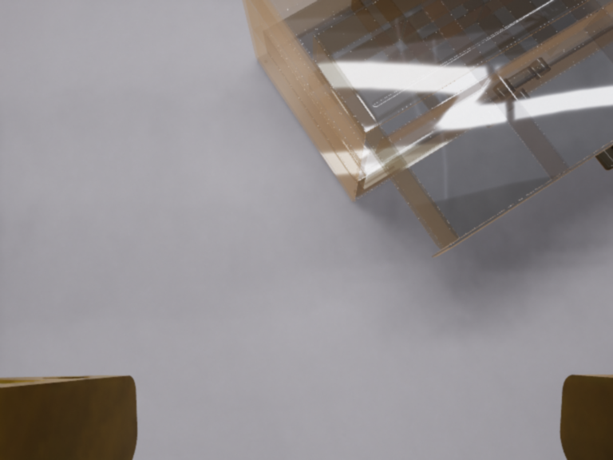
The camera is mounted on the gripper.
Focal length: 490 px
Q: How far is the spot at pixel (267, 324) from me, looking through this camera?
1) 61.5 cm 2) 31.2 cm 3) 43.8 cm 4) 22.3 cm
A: 2)
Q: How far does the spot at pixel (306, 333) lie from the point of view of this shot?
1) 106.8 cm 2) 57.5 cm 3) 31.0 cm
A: 3)
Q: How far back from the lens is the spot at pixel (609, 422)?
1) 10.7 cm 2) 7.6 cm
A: 2)
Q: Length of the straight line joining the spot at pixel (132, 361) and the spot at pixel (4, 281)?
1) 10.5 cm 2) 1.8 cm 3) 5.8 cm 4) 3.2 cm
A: 1)
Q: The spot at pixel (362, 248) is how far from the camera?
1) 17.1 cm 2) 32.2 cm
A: 2)
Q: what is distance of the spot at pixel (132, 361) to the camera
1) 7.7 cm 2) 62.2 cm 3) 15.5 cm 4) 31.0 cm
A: 4)
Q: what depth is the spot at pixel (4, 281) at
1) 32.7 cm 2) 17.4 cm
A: 1)
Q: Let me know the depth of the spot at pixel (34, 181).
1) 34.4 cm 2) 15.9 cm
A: 1)
